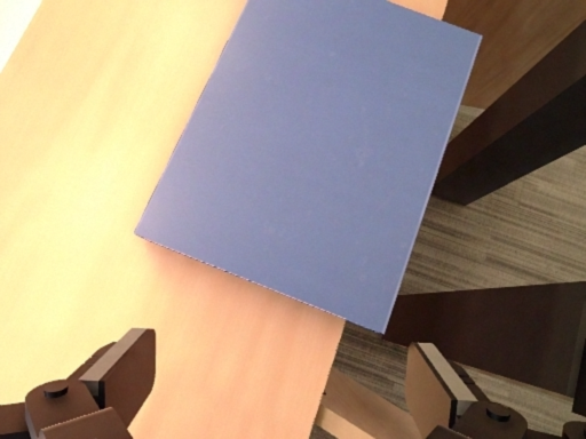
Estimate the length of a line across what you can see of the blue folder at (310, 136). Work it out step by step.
Physical size ≈ 23.5 cm
Endpoints: (201, 93), (433, 185)
Size in the image = sqrt((433 - 201)^2 + (185 - 93)^2) = 250 px
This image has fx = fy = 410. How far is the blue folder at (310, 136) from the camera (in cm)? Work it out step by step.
Distance = focal length * physical size / size in the image = 410 * 23.5 / 250 = 38.5 cm
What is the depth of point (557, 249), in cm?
134.8
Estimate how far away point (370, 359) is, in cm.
124.4
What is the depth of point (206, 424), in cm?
36.5
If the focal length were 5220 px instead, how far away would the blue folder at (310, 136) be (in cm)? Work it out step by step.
Distance = focal length * physical size / size in the image = 5220 * 23.5 / 250 = 490.7 cm
